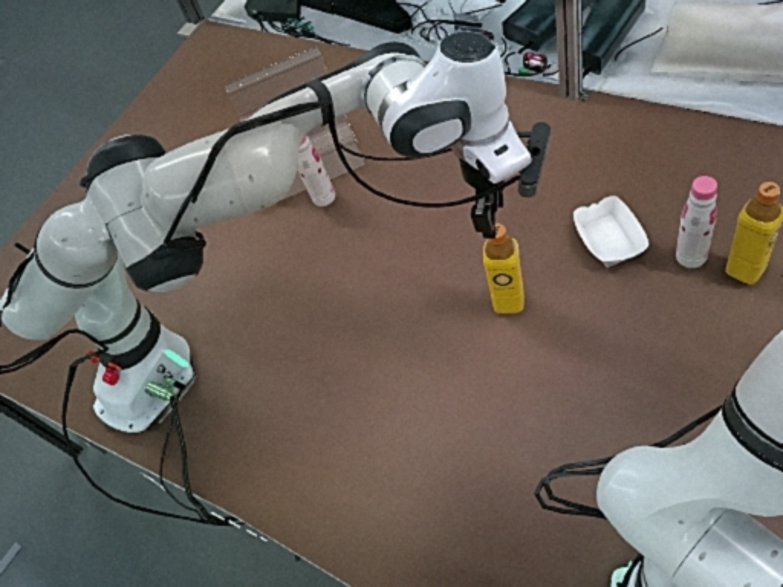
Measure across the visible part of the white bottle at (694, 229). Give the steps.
Real size: about 5.5 cm
Edges: (680, 226), (712, 233)
Size in pixels = sqrt((712 - 680)^2 + (233 - 226)^2) = 33 px
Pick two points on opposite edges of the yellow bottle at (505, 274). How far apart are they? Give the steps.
Real size: about 5.9 cm
Edges: (488, 277), (521, 273)
Size in pixels = sqrt((521 - 488)^2 + (277 - 273)^2) = 33 px
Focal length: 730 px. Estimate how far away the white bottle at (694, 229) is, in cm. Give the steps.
Distance = focal length * real size / size in pixels = 730 * 5.5 / 33 = 121.7 cm
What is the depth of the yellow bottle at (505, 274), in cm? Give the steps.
Distance = focal length * real size / size in pixels = 730 * 5.9 / 33 = 130.5 cm
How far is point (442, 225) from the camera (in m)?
1.578
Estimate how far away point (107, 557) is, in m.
2.112
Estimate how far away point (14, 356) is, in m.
1.644
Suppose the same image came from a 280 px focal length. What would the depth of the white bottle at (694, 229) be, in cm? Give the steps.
Distance = focal length * real size / size in pixels = 280 * 5.5 / 33 = 46.7 cm
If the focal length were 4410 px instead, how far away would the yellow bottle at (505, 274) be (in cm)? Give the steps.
Distance = focal length * real size / size in pixels = 4410 * 5.9 / 33 = 788.5 cm
